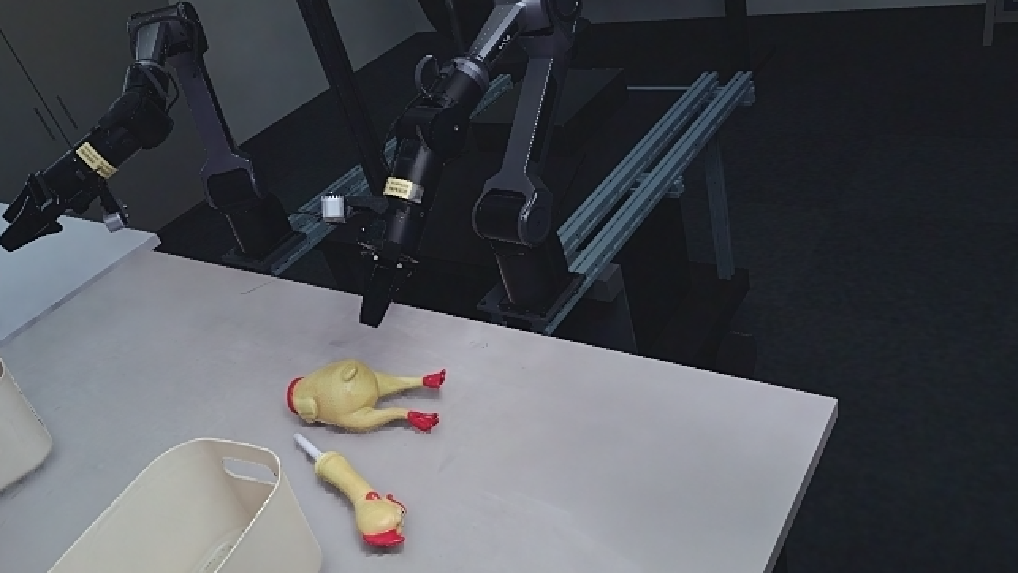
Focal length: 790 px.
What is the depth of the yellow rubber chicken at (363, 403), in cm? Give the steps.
Real size ≈ 8.4 cm
Opposite edges: (361, 430), (368, 365)
Apparent size = √((368 − 361)² + (430 − 365)²) = 65 px
Depth = focal length × real size / apparent size = 790 × 8.4 / 65 = 102.1 cm
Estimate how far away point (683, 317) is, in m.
1.827
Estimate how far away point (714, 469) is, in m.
0.829
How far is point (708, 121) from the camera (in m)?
1.461
